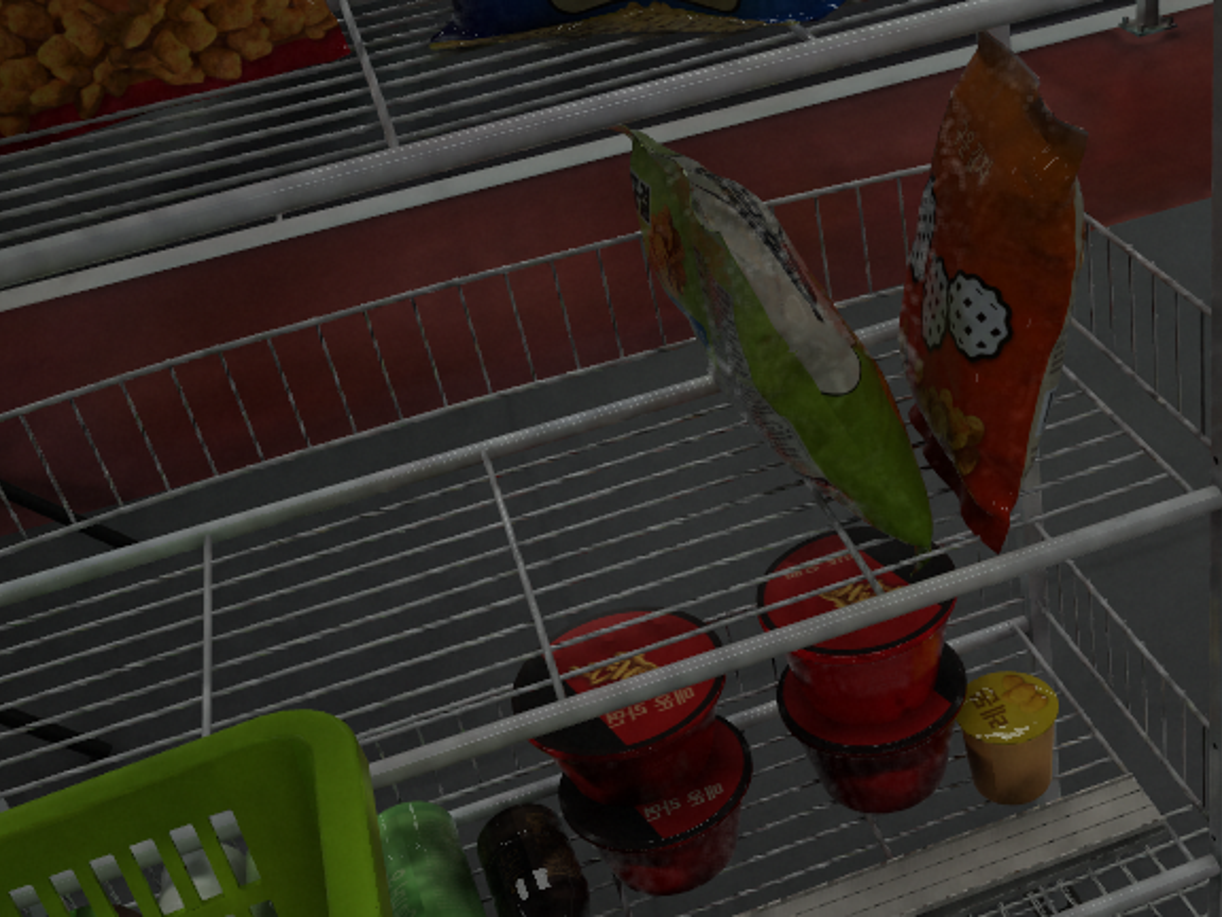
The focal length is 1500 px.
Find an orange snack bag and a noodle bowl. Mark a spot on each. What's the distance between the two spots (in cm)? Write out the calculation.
Orange snack bag: pixel (998, 283), depth: about 69.4 cm
Noodle bowl: pixel (860, 777), depth: about 92.9 cm
Offset across the image: about 28.3 cm
Depth offset = 92.9 - 69.4 = 23.5 cm
Straight-line distance = sqrt(offset across the image^2 + depth offset^2) = sqrt(28.3^2 + 23.5^2) = 36.8 cm
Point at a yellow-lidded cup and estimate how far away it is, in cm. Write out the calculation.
Pixel: (1002, 720)
Edge pixels: (998, 804), (1011, 671)
Size in pixels = sqrt((1011 - 998)^2 + (804 - 671)^2) = 134 px
True size: about 8.4 cm
Distance = focal length * true size / size in pixels = 1500 * 8.4 / 134 = 94.0 cm
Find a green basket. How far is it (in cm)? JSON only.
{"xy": [270, 765], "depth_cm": 47.0}
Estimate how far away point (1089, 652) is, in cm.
159.5
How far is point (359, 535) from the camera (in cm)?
198.5
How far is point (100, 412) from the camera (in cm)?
238.5
